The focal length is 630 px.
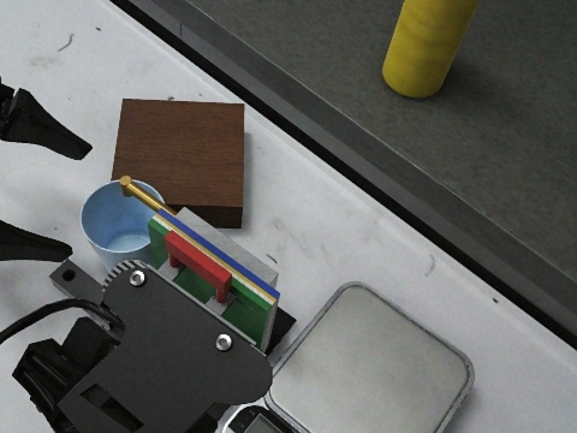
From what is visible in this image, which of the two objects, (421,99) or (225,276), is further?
(421,99)

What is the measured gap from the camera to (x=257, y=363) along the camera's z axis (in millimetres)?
243

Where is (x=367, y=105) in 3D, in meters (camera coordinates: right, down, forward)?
(0.077, -0.110, 0.630)

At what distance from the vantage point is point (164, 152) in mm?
637

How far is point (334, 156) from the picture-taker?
0.71 metres

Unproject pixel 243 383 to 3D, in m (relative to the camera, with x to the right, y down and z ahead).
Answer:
(-0.017, 0.064, 0.242)

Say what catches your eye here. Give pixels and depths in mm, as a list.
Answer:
- red bar [191, 255]: 459 mm
- blue plate [218, 254]: 492 mm
- yellow squeeze bottle [436, 39]: 569 mm

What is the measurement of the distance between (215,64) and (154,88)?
0.259ft

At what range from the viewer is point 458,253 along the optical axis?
0.66 m

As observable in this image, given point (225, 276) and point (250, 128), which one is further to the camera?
point (250, 128)

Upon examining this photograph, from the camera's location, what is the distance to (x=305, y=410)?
529 millimetres

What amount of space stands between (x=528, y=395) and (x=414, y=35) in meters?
0.34

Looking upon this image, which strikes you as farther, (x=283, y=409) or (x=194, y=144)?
(x=194, y=144)

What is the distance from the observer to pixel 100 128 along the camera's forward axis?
27.54 inches

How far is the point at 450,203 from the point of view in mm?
598

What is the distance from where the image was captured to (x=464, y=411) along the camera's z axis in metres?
0.58

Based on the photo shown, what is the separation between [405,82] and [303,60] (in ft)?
0.35

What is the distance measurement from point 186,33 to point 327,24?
179 millimetres
